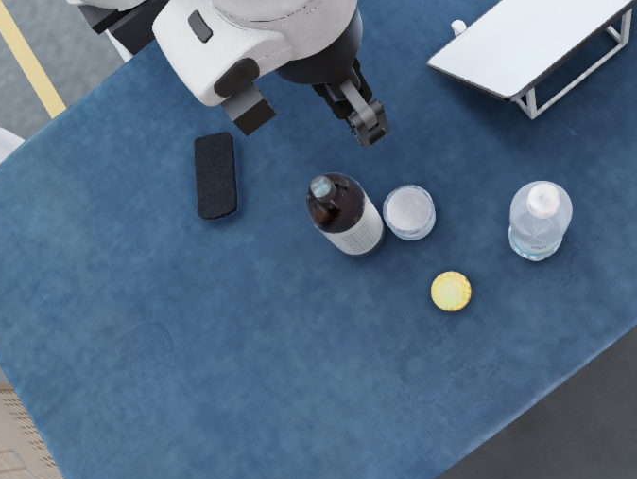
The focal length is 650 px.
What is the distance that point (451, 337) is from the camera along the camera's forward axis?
0.758m

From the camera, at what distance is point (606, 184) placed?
0.751m

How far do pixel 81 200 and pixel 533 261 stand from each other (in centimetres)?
61.7

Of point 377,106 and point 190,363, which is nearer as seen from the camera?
point 377,106

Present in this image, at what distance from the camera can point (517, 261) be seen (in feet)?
2.486

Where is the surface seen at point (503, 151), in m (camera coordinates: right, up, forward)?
(0.230, 0.109, 0.794)

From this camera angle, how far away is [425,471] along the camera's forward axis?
0.729 metres

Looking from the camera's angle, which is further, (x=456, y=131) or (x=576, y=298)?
(x=456, y=131)

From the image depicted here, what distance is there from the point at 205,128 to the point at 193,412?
380mm

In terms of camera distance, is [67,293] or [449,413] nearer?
[449,413]

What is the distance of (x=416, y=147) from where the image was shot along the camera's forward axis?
826 mm

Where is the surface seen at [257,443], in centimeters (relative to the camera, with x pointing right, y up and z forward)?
(-7.5, -25.1, 79.1)

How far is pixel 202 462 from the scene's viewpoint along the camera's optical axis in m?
0.804

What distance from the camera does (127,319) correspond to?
877 millimetres

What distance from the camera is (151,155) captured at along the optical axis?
3.035 ft

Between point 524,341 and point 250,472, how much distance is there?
14.49 inches

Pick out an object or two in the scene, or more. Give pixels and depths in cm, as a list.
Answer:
- clear water bottle (538, 238): 63.4 cm
- easel (528, 111): 77.8 cm
- yellow round lid (454, 288): 76.3 cm
- black eraser (212, 185): 86.3 cm

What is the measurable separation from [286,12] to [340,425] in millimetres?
529
